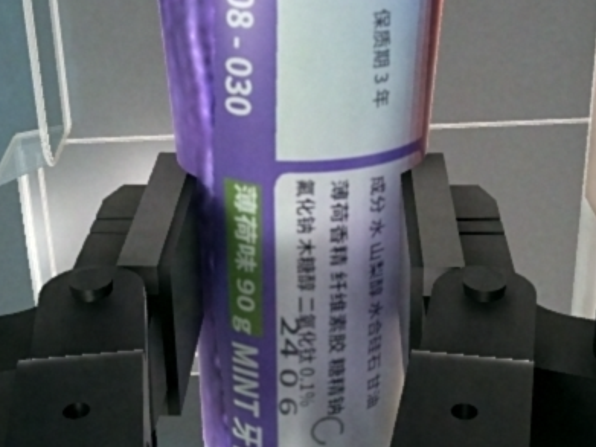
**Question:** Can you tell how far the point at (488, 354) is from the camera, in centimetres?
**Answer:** 12.8 centimetres

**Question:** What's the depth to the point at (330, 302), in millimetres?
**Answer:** 171 millimetres

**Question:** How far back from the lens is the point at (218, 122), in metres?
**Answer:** 0.165 metres

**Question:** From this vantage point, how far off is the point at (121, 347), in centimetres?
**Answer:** 13.1 centimetres

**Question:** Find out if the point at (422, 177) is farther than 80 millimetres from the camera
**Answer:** yep

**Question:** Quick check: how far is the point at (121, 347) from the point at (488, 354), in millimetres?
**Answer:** 39 millimetres

